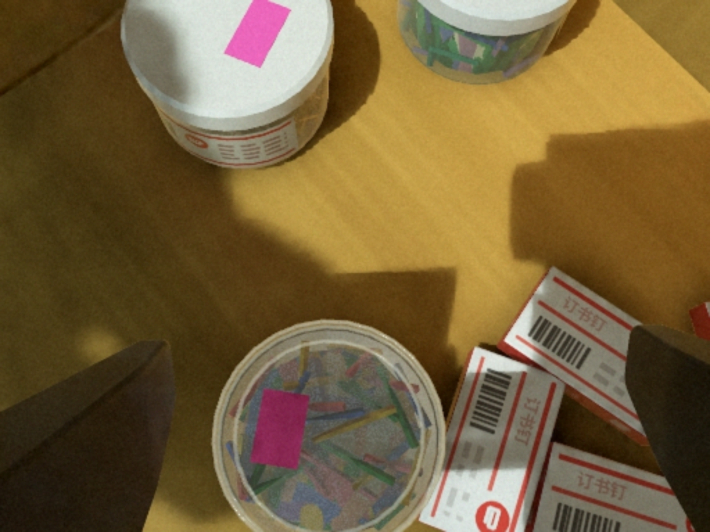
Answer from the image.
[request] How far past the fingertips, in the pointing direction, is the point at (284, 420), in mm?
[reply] 46
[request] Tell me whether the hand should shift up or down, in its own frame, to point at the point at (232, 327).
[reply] down
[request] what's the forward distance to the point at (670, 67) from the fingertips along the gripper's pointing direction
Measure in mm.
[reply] 151
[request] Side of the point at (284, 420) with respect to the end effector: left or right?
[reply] left
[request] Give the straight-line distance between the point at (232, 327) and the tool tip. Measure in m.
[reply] 0.115
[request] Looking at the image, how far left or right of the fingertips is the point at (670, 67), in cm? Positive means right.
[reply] +10.5
